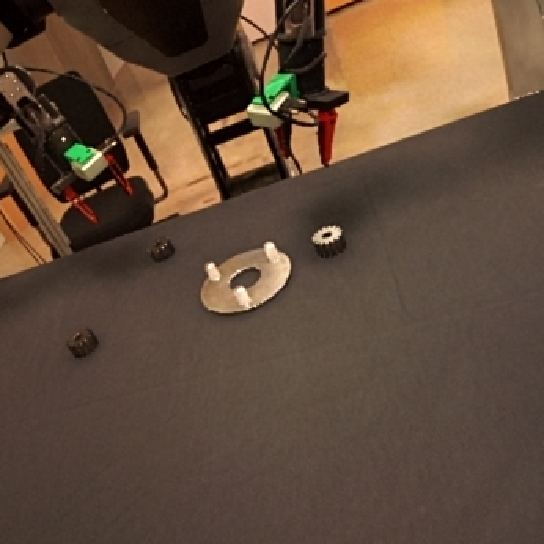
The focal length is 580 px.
the silver carrier plate seen at (219, 304) distance from viewpoint: 808 mm
the surface at (352, 249) distance from viewpoint: 813 mm
the surface at (224, 263) depth from viewpoint: 886 mm
farther from camera (the surface at (467, 521) vs the surface at (95, 352)): The surface at (95, 352)
deeper object, the surface at (47, 354) vs the surface at (310, 178): The surface at (310, 178)
